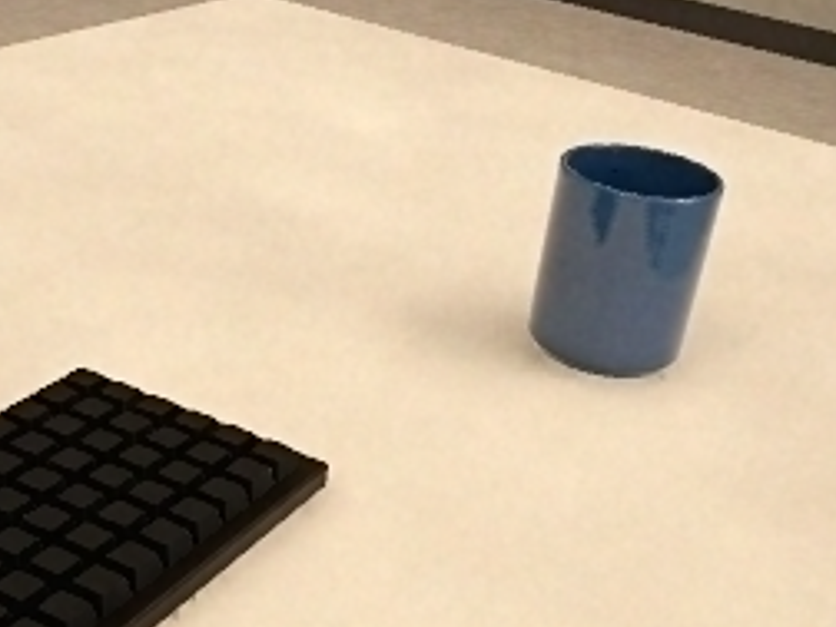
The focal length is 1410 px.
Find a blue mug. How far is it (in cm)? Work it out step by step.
Pixel: (588, 303)
Edge pixels: (592, 374), (649, 146)
Apparent size = sqrt((649 - 592)^2 + (374 - 146)^2) = 235 px
Physical size: about 12.2 cm
Depth = focal length * physical size / apparent size = 1410 * 12.2 / 235 = 73.2 cm
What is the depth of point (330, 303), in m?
0.747
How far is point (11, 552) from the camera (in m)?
0.492
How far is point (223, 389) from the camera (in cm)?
65.3
